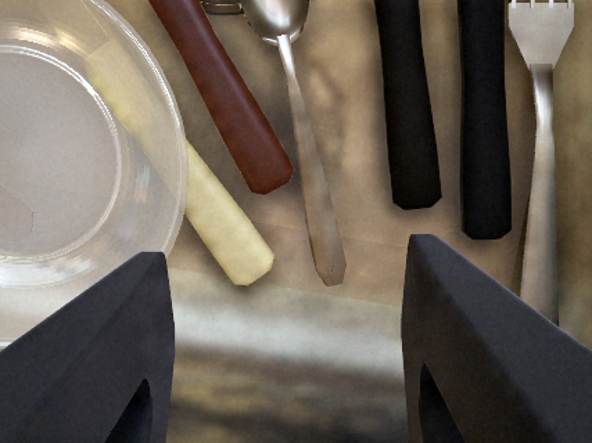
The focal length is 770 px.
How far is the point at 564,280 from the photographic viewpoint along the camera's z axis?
0.888 feet

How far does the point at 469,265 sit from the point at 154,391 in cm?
3.5

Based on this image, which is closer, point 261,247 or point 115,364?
point 115,364

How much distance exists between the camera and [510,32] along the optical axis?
26.5 centimetres

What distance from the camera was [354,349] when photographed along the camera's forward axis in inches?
10.78

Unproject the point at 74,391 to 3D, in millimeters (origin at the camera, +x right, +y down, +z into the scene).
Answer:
(-16, 12, 56)

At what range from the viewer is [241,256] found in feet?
0.866

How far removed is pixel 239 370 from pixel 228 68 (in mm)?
103

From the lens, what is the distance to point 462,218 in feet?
0.875

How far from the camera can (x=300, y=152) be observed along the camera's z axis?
10.53 inches

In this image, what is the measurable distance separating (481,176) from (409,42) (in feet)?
0.168

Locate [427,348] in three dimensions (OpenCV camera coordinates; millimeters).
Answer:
(12, 12, 72)

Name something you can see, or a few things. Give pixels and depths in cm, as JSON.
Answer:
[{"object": "teaspoon", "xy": [312, 205], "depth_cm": 27.1}, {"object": "black handled knife", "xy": [408, 143], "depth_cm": 26.1}, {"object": "red handled knife", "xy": [251, 150], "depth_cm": 26.0}, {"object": "cream handled knife", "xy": [210, 220], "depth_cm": 26.3}]

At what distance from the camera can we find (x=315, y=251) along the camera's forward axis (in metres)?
0.274

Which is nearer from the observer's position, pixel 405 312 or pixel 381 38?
pixel 405 312

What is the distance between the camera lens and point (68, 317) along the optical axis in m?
0.066

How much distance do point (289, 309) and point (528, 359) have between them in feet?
0.746

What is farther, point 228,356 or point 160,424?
point 228,356
